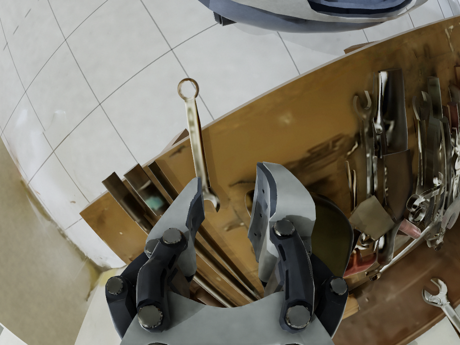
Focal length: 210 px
Counting only the direction the gripper points, the long dark bar at <203, 233> is ahead of the jaw tips by 2.9 centimetres.
Relative to the fingertips, the closer of the small silver wrench at <189, 104> and the dull wrench at <368, 111> is the small silver wrench.
The sideways correction needed to align the end effector with the long dark bar at <203, 233> is 2.6 centimetres to the left.
